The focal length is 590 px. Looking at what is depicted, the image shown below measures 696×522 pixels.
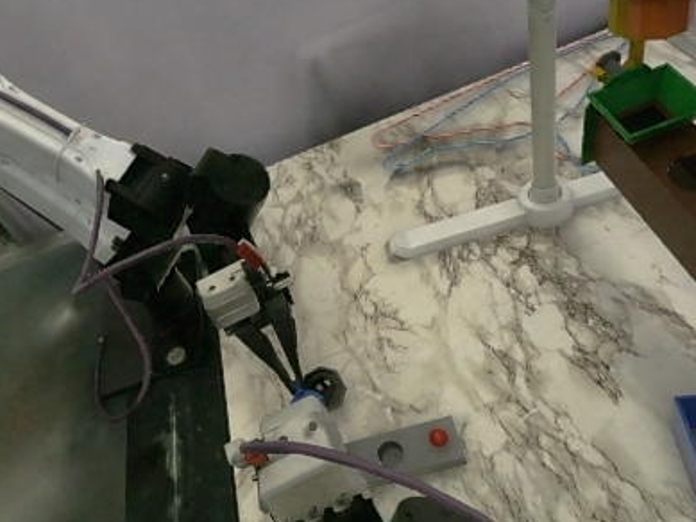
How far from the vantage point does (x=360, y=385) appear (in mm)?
649

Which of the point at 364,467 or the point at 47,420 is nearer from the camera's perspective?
the point at 364,467

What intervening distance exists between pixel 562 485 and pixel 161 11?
0.755m

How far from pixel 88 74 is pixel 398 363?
61.2 cm

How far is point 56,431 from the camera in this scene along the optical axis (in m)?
0.713

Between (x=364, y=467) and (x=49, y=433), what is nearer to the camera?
(x=364, y=467)

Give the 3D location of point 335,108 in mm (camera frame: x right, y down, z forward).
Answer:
(-25, -248, 971)

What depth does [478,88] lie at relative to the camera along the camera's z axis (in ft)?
3.067

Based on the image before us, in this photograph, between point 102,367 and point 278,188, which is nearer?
point 102,367

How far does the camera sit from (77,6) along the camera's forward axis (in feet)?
2.552

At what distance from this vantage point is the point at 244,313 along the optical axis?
48.9 centimetres

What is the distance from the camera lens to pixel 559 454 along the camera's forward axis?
55.2cm

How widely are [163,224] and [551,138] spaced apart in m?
0.412

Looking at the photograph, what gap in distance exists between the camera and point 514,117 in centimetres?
86.9

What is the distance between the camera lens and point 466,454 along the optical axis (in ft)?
1.876

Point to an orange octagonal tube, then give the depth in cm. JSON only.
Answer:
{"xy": [677, 11], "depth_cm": 38.4}

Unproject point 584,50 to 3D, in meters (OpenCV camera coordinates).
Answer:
(0.341, -0.308, 0.923)

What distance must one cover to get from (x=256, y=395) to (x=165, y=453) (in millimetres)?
122
